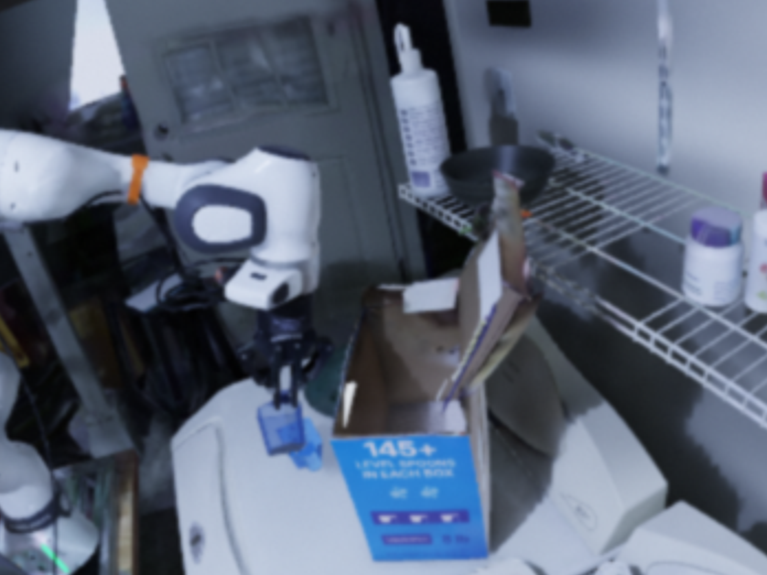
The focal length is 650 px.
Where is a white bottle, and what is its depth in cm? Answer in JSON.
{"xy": [417, 98], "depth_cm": 101.1}
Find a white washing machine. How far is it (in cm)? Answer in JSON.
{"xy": [203, 540], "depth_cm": 100.3}
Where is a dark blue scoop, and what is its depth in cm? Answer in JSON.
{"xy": [289, 432], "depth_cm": 91.0}
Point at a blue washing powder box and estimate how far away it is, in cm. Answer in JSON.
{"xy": [415, 483], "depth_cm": 74.3}
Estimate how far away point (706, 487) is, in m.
1.141
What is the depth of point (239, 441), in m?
1.129
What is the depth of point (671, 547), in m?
0.628
